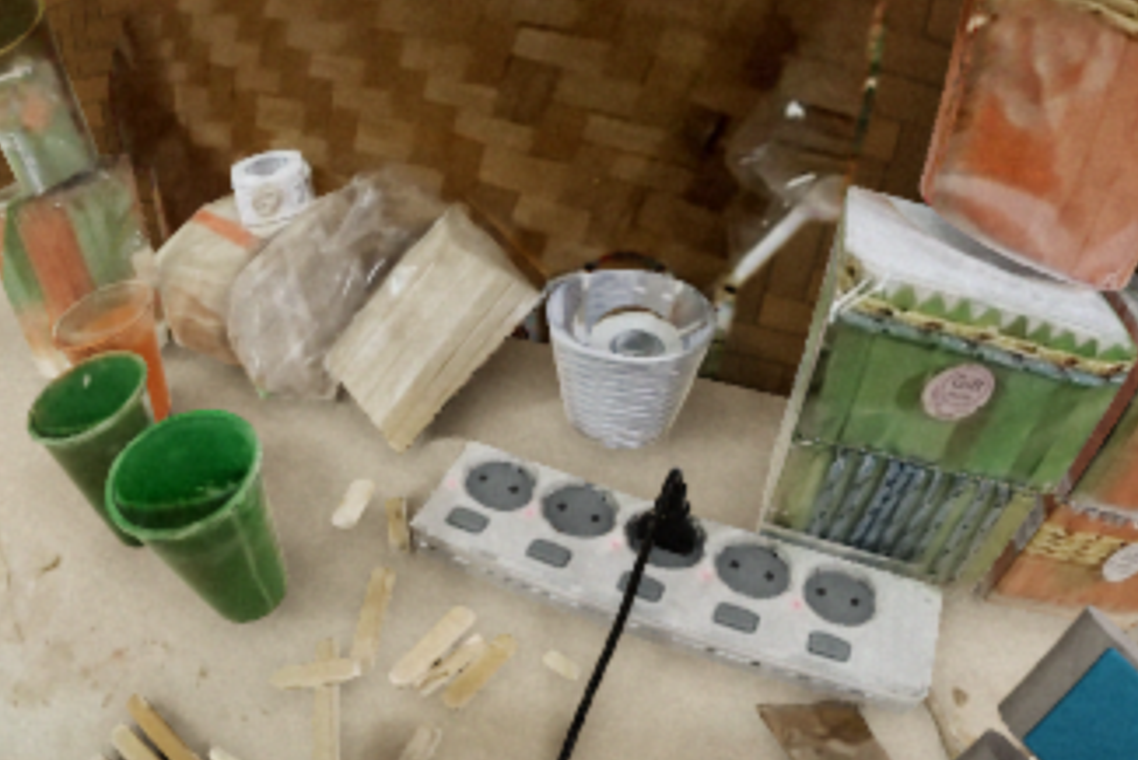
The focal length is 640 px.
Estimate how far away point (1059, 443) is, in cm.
21.8
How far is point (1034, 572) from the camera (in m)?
0.28
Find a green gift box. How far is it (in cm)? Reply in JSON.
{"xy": [943, 401], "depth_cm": 22.2}
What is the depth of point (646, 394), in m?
0.33
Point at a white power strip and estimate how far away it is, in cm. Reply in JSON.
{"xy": [789, 625], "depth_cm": 25.9}
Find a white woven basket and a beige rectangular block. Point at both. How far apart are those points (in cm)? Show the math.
White woven basket: at (628, 411), depth ≈ 33.4 cm
Beige rectangular block: at (425, 344), depth ≈ 33.9 cm
Difference in the image plane ≈ 11.8 cm
Depth difference = 33.9 - 33.4 = 0.5 cm
Total distance = √(difference in the image plane² + depth difference²) = √(11.8² + 0.5²) = 11.8 cm
